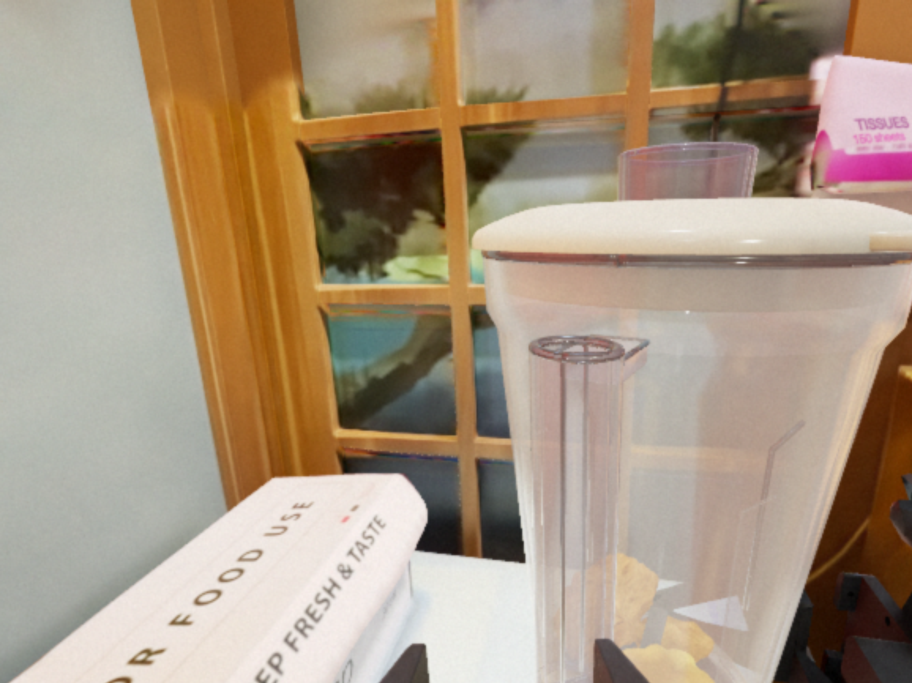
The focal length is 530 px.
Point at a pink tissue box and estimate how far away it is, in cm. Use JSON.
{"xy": [887, 103], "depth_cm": 40.1}
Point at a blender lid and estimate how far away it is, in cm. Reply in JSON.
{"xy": [781, 216], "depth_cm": 11.6}
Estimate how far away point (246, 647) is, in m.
0.301
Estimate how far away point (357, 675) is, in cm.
42.2
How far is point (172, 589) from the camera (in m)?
0.368
